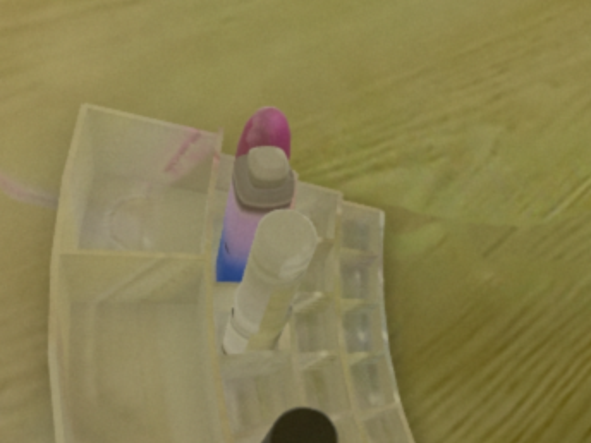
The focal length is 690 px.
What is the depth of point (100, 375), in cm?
24.9
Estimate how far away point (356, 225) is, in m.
0.308
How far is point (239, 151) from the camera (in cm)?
24.3
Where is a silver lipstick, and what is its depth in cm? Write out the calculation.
Position in the image: (263, 306)
Opposite edges: (247, 263), (300, 281)
Span in pixels = √((300 − 247)² + (281 − 263)²) = 56 px
Real span ≈ 1.6 cm
Distance = focal length × real span / span in pixels = 690 × 1.6 / 56 = 19.7 cm
